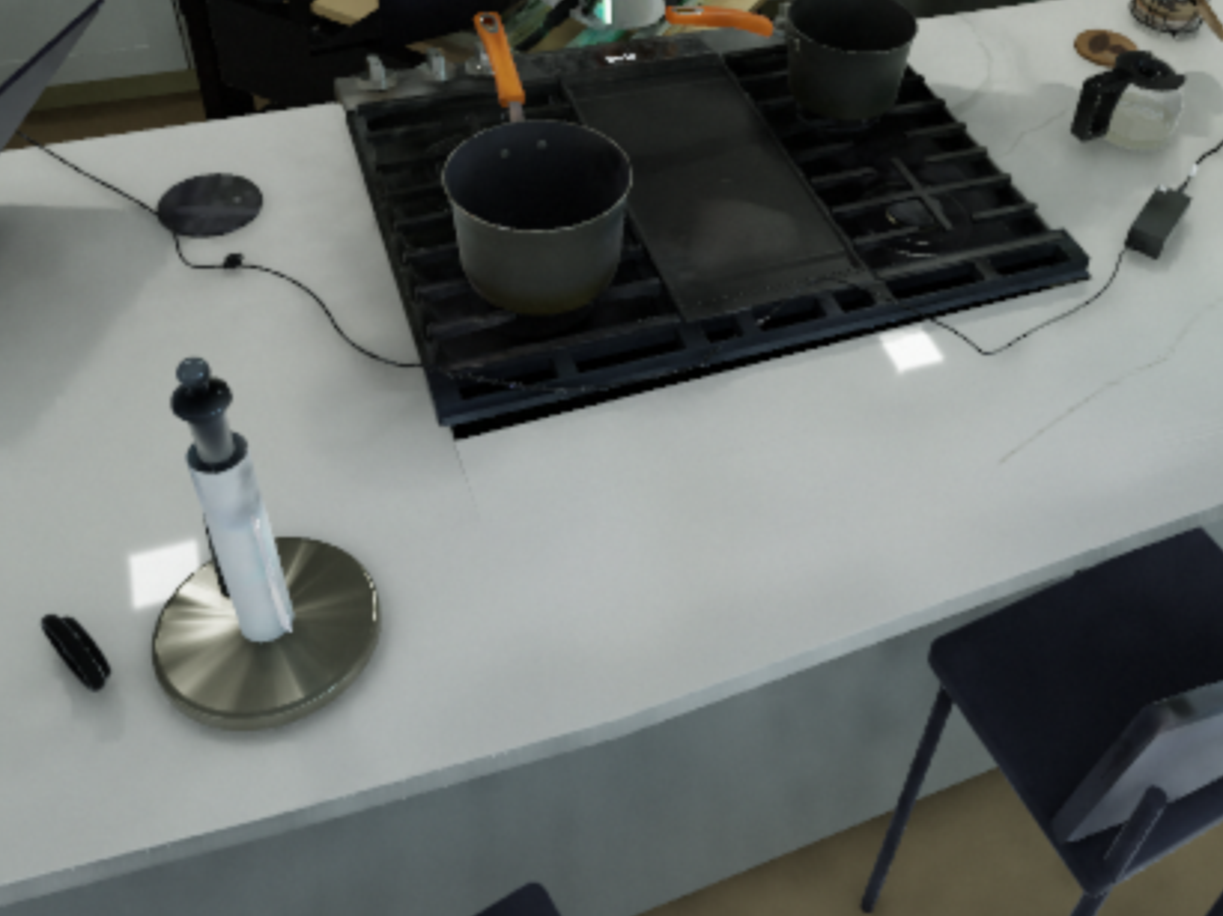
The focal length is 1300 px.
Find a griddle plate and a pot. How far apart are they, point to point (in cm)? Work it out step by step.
Griddle plate: at (675, 123), depth ≈ 166.5 cm
Pot: at (544, 249), depth ≈ 129.3 cm
Difference across the image ≈ 19.4 cm
Depth difference = 166.5 - 129.3 = 37.2 cm
Distance = sqrt(difference across the image^2 + depth difference^2) = sqrt(19.4^2 + 37.2^2) = 42.0 cm
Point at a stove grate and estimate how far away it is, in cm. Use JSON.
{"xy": [371, 141], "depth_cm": 157.6}
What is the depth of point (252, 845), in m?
1.31
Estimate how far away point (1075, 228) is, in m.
1.64
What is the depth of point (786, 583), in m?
1.19
